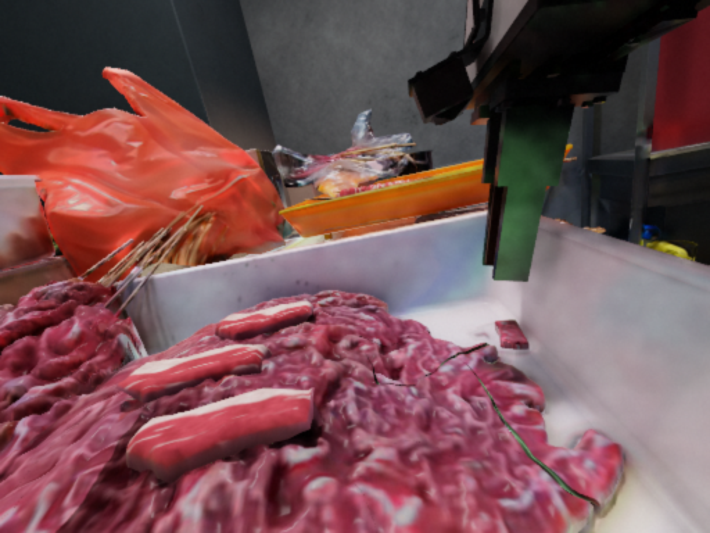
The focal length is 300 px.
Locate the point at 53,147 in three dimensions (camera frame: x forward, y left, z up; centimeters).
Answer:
(41.4, 42.1, 16.5)

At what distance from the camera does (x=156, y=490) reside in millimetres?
84

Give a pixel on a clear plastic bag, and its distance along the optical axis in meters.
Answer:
(301, 165), 0.616 meters

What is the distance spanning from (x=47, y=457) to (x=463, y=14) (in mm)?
2122

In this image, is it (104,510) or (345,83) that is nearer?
(104,510)

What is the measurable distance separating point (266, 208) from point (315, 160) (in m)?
0.172

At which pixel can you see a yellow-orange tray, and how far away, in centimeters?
(441,185), 34.5 centimeters

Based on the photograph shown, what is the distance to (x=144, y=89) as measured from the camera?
1.648 feet

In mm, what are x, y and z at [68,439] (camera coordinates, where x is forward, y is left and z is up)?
(115, 111, -67)

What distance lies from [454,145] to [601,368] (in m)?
1.874

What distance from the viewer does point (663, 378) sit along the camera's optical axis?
0.091 m

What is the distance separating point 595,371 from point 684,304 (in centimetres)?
4.4

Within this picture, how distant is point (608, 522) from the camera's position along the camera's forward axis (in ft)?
0.273

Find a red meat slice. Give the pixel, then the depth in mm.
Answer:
(194, 440), 89 mm

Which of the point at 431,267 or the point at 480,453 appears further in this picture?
the point at 431,267

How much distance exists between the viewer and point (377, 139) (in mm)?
613

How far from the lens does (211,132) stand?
542mm

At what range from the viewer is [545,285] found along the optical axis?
154mm

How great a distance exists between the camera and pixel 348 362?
0.138 metres

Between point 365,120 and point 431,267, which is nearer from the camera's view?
point 431,267
